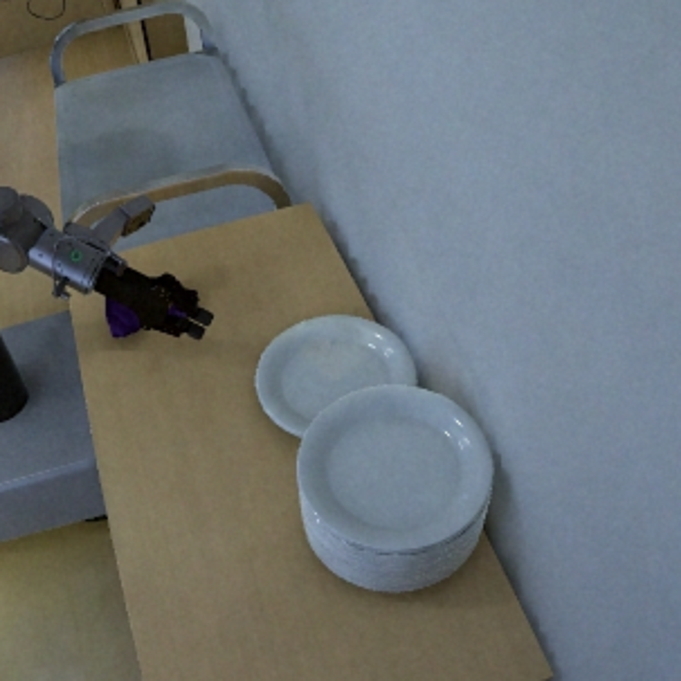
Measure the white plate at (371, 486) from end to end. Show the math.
Physical span ~ 19.9 cm
Endpoints: (296, 469), (493, 469)
Span in the image = 493 - 296 = 197 px
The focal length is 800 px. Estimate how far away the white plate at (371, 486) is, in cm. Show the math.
Distance from the camera = focal length * physical span / span in the image = 800 * 19.9 / 197 = 80.8 cm
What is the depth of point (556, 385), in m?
0.620
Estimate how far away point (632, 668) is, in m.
0.586
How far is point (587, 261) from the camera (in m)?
0.520
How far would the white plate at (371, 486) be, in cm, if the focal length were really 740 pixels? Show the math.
Distance from the camera = focal length * physical span / span in the image = 740 * 19.9 / 197 = 74.8 cm
